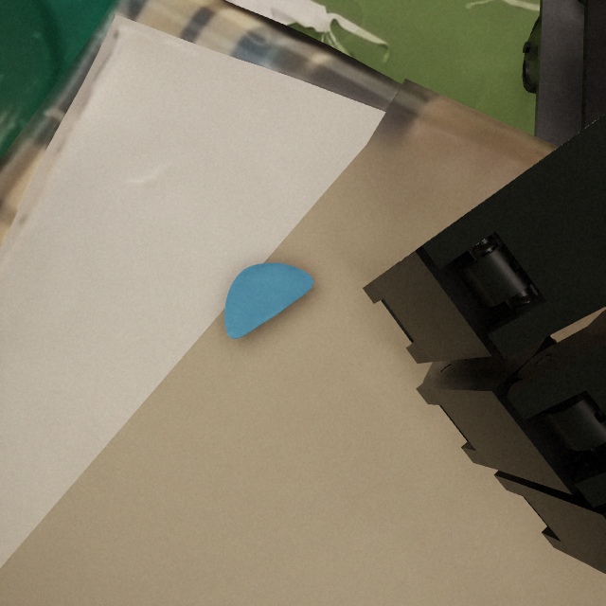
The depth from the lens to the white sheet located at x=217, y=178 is twenty-seven centimetres.
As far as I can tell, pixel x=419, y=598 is twenty-four centimetres from the camera.
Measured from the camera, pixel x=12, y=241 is twenty-six centimetres away.
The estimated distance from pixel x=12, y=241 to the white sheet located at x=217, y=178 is nine centimetres.
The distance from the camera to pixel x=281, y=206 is twenty-seven centimetres.
